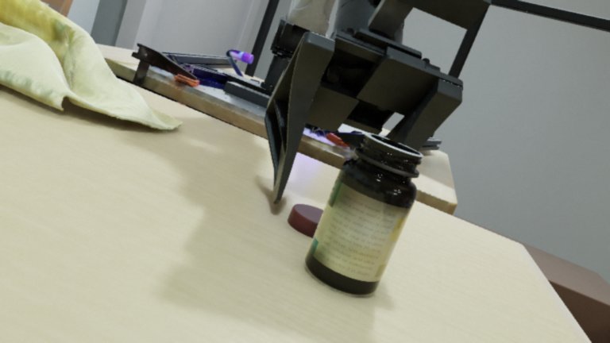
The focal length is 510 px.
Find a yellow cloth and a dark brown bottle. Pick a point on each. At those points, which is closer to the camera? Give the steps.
Yellow cloth: pixel (34, 32), depth ≈ 51.3 cm
Dark brown bottle: pixel (346, 240), depth ≈ 28.5 cm
Depths: 28.5 < 51.3
Answer: dark brown bottle
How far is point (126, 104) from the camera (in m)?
0.48
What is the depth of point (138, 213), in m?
0.30
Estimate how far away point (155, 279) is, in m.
0.23
